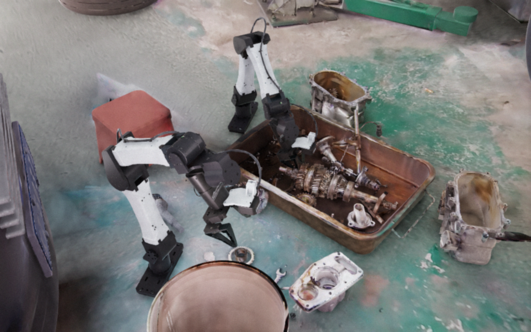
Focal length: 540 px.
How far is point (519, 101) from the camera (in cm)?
227.7
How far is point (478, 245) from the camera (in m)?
1.591
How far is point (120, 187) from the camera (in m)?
1.371
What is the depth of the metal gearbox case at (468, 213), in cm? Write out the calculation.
Physical span ≈ 24.3 cm
Opposite edges: (449, 181), (491, 251)
Apparent span = √((491 − 449)² + (251 − 181)²) = 82 px
Depth = focal length × physical span ÷ apparent span = 540 × 24.3 ÷ 82 = 160.0 cm
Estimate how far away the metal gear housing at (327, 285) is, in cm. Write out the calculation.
Physical span ≈ 13.4 cm
Opposite edges: (308, 267), (342, 299)
Apparent span = √((342 − 308)² + (299 − 267)²) = 47 px
Depth = focal length × physical span ÷ apparent span = 540 × 13.4 ÷ 47 = 154.0 cm
